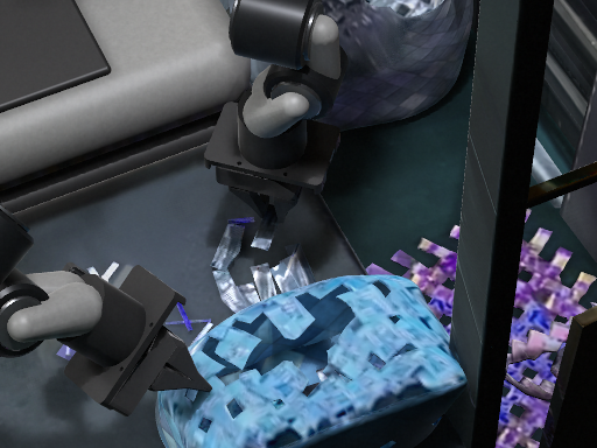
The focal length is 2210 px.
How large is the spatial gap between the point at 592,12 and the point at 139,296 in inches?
25.01

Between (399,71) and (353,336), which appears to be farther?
(399,71)

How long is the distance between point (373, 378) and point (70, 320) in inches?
10.62

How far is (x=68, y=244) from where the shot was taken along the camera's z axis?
1.954 m

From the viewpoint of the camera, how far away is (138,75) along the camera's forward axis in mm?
2079

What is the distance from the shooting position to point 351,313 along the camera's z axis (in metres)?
1.885

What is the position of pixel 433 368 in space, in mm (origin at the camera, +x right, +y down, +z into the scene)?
(107, 114, 1760)

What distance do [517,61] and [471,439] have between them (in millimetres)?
486

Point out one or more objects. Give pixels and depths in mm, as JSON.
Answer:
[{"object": "silver strip", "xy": [267, 235], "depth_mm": 1911}]

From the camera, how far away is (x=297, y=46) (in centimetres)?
169.4

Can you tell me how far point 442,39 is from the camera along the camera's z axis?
7.180 feet

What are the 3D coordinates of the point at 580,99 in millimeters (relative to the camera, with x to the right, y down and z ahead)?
(277, -122, 2178)

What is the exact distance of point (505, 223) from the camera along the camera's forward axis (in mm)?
1572

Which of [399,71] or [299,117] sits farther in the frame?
[399,71]

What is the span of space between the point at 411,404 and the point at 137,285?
0.789 ft

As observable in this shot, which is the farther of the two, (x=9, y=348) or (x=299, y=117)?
(x=299, y=117)

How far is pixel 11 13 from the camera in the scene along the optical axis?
2112 millimetres

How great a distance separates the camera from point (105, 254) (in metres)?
1.947
